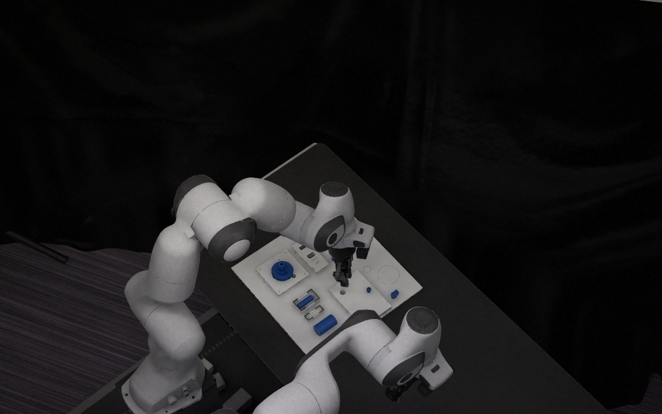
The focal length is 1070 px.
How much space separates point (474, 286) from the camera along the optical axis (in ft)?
9.88

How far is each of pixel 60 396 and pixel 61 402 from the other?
0.02 metres

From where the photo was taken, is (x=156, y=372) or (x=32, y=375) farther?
(x=32, y=375)

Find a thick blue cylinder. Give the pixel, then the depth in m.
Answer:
(328,320), 2.899 m

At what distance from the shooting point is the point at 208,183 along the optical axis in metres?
2.38

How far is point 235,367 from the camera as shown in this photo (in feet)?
11.99

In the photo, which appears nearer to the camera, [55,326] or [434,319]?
[434,319]

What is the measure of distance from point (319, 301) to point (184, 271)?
26.67 inches

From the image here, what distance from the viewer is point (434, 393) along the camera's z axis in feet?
9.28

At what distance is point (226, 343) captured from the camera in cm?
370.4

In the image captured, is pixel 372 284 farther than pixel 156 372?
Yes

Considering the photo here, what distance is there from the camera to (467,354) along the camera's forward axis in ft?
9.49

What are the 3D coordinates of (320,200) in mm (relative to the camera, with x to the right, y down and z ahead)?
(-25, -15, 2674)

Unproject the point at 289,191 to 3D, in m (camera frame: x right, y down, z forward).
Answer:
(-0.122, -0.047, 3.182)

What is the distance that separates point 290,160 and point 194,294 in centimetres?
82.3

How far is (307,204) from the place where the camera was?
10.357ft

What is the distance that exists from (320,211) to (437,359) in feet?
1.73

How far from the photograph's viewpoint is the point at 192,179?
7.788ft
